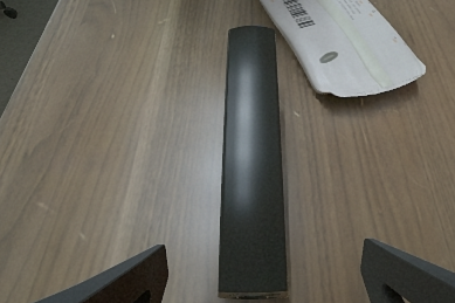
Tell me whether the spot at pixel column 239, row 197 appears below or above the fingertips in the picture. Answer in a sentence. The spot at pixel column 239, row 197 appears above the fingertips in the picture.
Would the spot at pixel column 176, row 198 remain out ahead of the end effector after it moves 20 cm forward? No.
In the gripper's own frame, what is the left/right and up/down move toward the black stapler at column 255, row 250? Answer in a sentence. The gripper should go 0.3 cm to the left and 1.3 cm down.
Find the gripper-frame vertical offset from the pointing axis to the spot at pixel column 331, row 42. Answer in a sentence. The TCP, moving up or down in the tool frame to center on the spot at pixel column 331, row 42, needs to go 8.8 cm up.
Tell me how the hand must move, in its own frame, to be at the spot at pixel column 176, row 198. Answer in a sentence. In the end effector's own frame, reaching the spot at pixel column 176, row 198 takes a move of 5.6 cm to the left, 1.4 cm down and 7.4 cm forward.
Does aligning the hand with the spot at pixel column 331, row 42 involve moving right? Yes.
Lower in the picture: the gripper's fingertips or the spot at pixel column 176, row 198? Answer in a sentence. The gripper's fingertips are lower in the picture.
